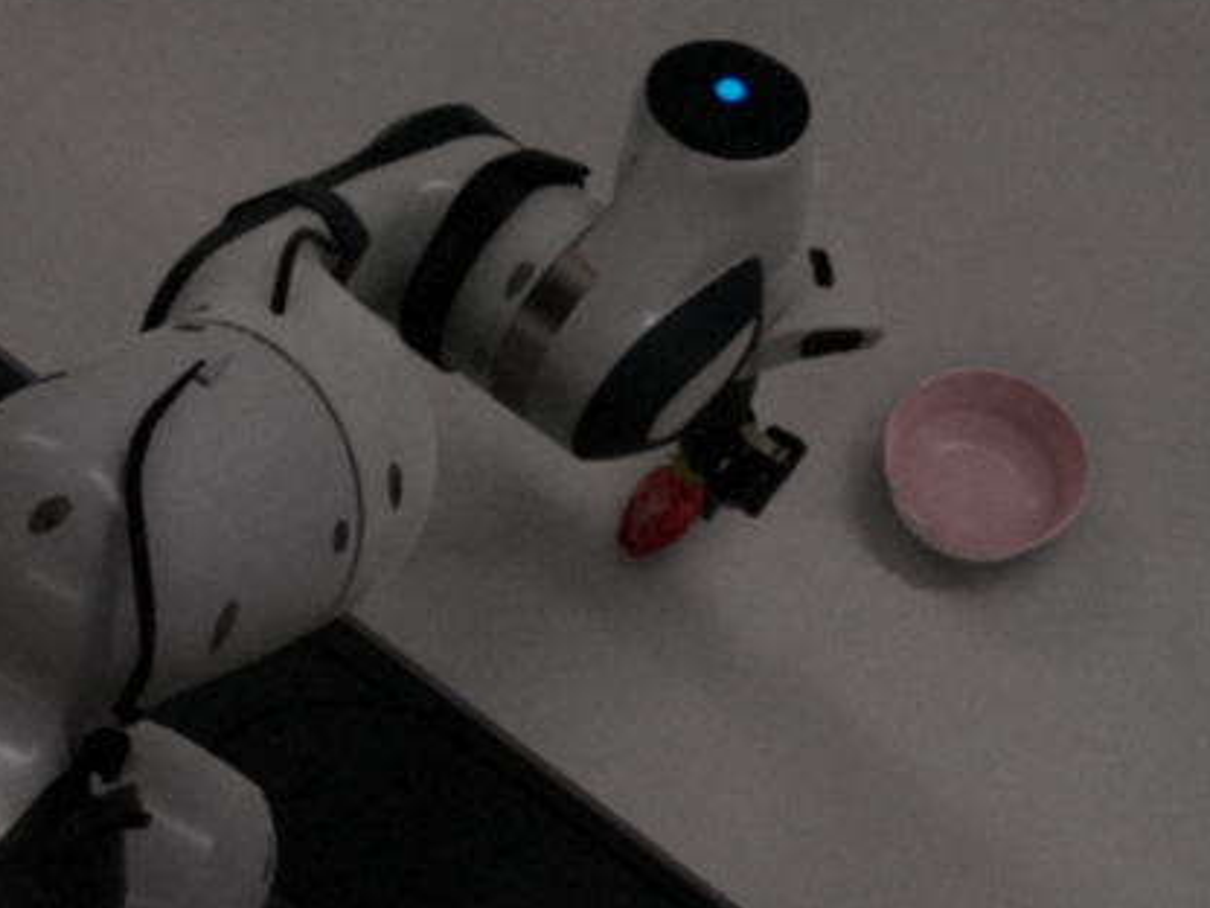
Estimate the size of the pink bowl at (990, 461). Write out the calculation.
Physical size: about 12.0 cm
Edges: (940, 372), (1028, 549)
Apparent size = sqrt((1028 - 940)^2 + (549 - 372)^2) = 198 px
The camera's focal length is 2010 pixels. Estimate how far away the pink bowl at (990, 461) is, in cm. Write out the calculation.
Distance from the camera = focal length * physical size / apparent size = 2010 * 12.0 / 198 = 121.8 cm
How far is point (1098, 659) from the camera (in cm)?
115.4
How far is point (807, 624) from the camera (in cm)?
116.7
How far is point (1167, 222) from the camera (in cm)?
128.7
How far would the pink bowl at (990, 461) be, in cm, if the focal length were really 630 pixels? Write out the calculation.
Distance from the camera = focal length * physical size / apparent size = 630 * 12.0 / 198 = 38.2 cm
